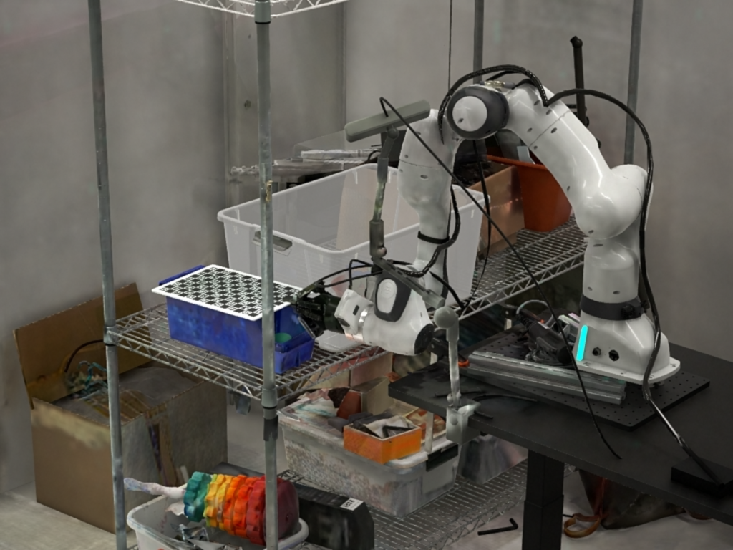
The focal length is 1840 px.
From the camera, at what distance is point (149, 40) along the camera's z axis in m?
4.897

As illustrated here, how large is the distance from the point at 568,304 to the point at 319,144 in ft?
2.743

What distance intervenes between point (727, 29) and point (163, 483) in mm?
1850

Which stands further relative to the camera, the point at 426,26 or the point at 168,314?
the point at 426,26

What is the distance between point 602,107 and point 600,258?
4.141ft

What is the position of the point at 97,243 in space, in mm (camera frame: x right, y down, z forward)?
(-723, -86, 4949)

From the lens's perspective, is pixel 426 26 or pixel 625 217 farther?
pixel 426 26

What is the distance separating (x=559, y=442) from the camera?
3.547 m

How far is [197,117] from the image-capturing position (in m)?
5.088

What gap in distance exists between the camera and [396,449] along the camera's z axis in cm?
447.4

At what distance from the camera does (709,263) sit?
4.731m

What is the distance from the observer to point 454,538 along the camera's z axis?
15.513 ft

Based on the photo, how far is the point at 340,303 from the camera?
3.751m

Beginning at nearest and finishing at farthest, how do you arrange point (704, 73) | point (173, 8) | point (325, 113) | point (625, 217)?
point (625, 217)
point (704, 73)
point (173, 8)
point (325, 113)

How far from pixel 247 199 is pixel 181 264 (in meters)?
0.281

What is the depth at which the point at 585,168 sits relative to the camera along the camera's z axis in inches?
141.15

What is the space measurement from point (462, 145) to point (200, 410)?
1.009 m

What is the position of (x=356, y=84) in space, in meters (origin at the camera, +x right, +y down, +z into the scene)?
(-0.029, -0.562, 5.438)

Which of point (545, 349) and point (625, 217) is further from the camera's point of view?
point (545, 349)

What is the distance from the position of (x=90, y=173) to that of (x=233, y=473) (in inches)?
36.44

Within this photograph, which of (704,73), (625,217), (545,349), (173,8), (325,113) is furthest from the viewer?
(325,113)

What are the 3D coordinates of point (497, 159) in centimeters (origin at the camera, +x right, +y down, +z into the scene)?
(33.9, -29.8, 474.6)

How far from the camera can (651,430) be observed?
3606mm
